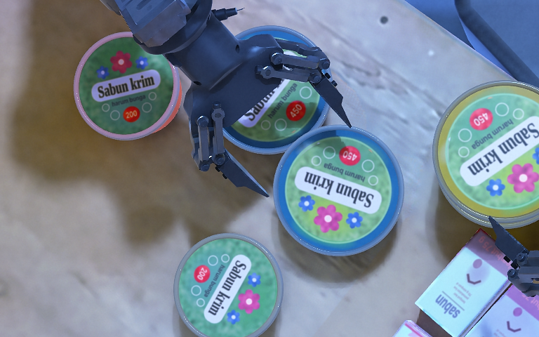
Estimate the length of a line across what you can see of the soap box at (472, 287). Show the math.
Physical span ~ 4.8 cm
Edges: (447, 265), (490, 303)
Span in pixels = sqrt((490 - 447)**2 + (303 - 265)**2) = 57 px
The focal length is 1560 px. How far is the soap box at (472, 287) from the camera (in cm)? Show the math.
Depth = focal length * physical span / span in pixels = 1560 * 4.8 / 57 = 131.4 cm
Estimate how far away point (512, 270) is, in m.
1.09
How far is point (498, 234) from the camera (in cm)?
112.8
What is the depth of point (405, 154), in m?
1.40
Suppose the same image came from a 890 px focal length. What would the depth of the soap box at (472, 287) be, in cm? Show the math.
Depth = focal length * physical span / span in pixels = 890 * 4.8 / 57 = 74.9 cm
